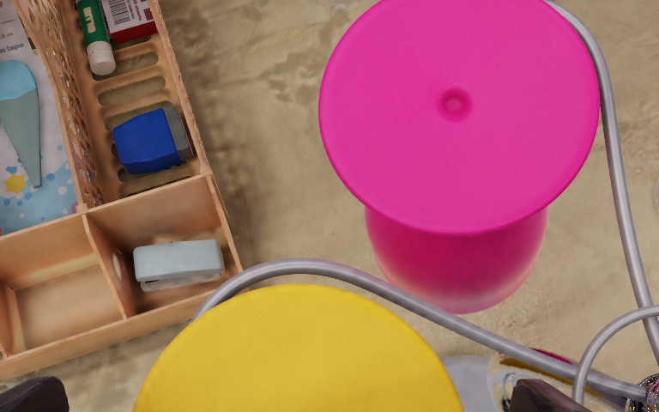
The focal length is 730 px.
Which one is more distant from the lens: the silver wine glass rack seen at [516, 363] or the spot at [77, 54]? The spot at [77, 54].
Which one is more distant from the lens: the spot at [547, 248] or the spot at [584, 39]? The spot at [547, 248].
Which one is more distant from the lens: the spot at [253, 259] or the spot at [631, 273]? The spot at [253, 259].
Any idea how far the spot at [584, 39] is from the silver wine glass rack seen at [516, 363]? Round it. About 11 cm.
